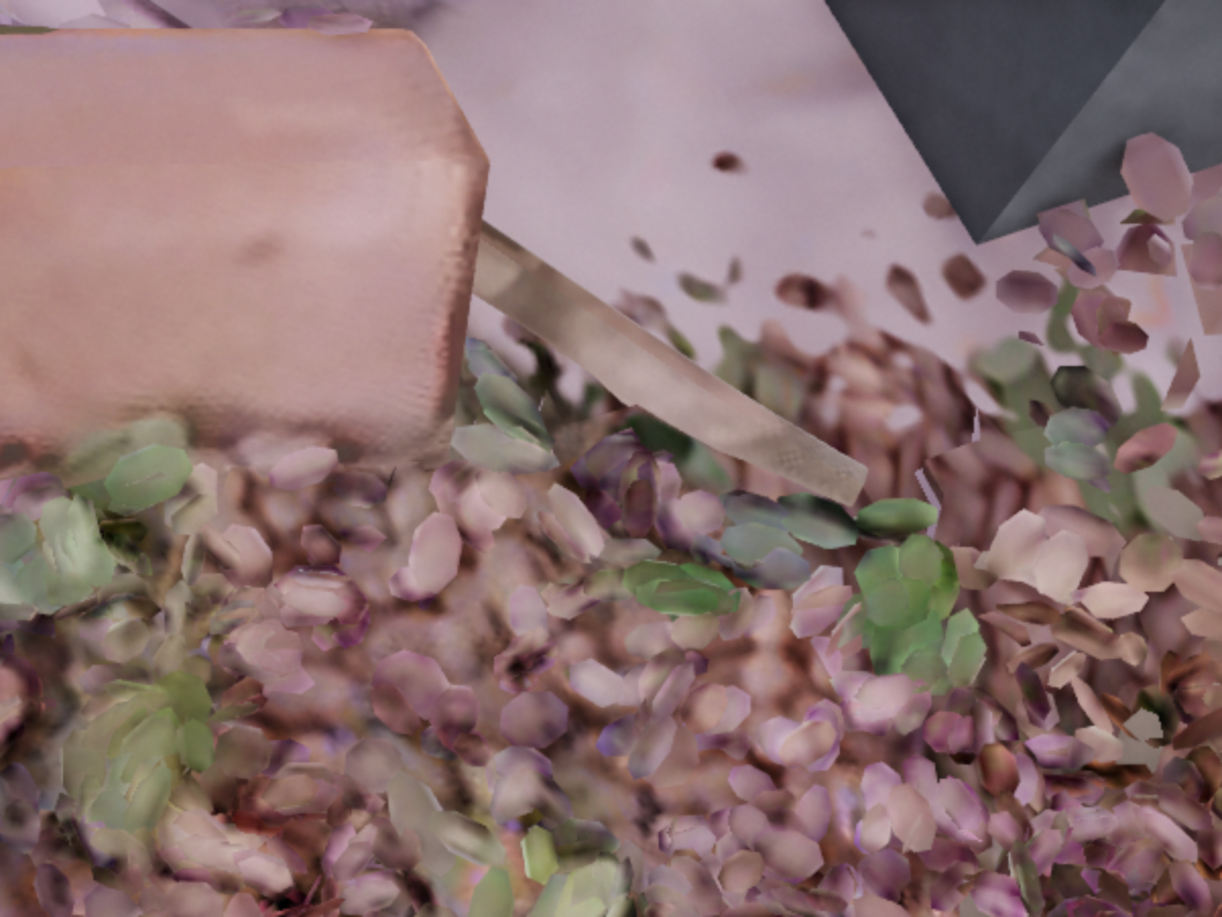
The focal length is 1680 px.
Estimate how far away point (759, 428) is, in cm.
50.7
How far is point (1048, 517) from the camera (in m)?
0.506
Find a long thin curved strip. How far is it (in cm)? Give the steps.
Location: (550, 293)
Edges: (639, 406), (676, 350)
Span in the image = sqrt((676 - 639)**2 + (406 - 350)**2) = 67 px
True span ~ 2.0 cm
Depth = focal length * true span / span in the image = 1680 * 2.0 / 67 = 50.1 cm
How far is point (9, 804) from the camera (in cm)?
41.7
